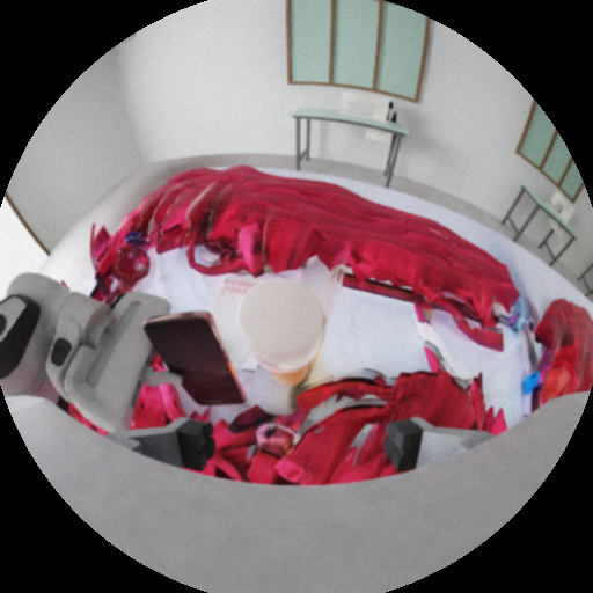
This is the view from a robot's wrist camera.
Estimate the distance that separates the phone @ 202,382 and pixel 404,497. Use inches. Roughly is fine. Approximately 10 in.
Which one is less deep in the scene, the phone @ 202,382 or pixel 404,497? Pretty sure it's pixel 404,497.
Report the depth value at pixel 269,306. Use inches. Roughly is fine. Looks like 6 in.
How far do you reckon pixel 218,231 is from pixel 269,306? Use inches. Roughly is fine. Just about 14 in.
Tell me which of pixel 129,378 and pixel 218,231 is more distant from the lens. Pixel 218,231 is the more distant one.
What margin of depth does pixel 279,266 have over pixel 388,449? Use inches. Roughly is fine. 12 in.
What's the range from the camera to pixel 92,395? Use inches. Roughly is fine. The camera is 5 in from pixel 92,395.
What distance is there between pixel 129,378 and pixel 279,266? Use inches. Roughly is fine. roughly 11 in
